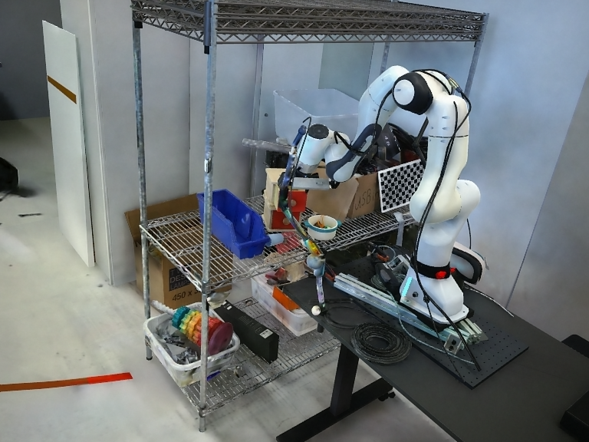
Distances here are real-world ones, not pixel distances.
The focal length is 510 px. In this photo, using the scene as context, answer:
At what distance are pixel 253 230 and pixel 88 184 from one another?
134.5cm

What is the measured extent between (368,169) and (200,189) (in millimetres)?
1105

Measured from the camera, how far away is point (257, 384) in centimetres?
215.5

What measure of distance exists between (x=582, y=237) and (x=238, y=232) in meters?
1.428

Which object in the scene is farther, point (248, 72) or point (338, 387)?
point (248, 72)

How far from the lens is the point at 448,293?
5.023 ft

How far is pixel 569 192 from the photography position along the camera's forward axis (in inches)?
83.44

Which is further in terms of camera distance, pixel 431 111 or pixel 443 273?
pixel 443 273

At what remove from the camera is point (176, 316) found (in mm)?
2159

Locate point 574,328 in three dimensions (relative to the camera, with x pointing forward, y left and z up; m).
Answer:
(2.224, -1.226, -0.471)

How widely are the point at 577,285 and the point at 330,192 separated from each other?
1.134 metres

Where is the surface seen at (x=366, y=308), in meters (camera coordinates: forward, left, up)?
(1.645, -0.232, -0.282)

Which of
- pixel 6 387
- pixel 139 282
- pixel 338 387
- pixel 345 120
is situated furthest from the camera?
pixel 139 282

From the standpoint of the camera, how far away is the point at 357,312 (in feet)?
5.371

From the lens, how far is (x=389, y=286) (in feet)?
5.524

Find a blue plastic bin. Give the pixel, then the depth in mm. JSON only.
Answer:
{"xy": [241, 222], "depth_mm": 2072}

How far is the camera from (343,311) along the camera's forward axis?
1633mm

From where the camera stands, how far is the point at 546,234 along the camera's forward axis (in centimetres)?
223.3
